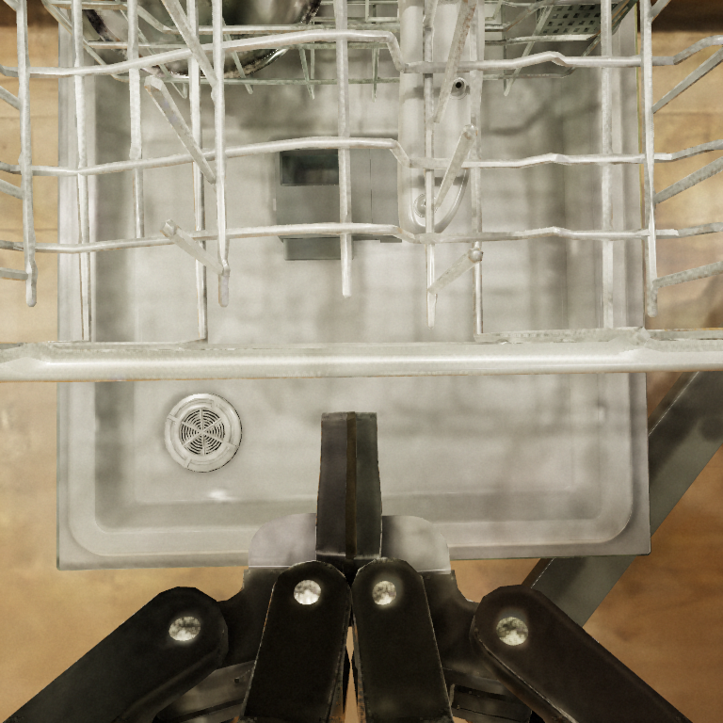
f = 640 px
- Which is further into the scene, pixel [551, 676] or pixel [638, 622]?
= pixel [638, 622]
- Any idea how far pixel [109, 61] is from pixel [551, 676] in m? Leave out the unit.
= 0.72
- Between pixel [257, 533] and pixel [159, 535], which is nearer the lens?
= pixel [257, 533]
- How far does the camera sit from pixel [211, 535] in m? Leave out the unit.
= 0.62
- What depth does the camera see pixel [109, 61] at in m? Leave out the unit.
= 0.65
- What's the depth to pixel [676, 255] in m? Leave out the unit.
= 0.86
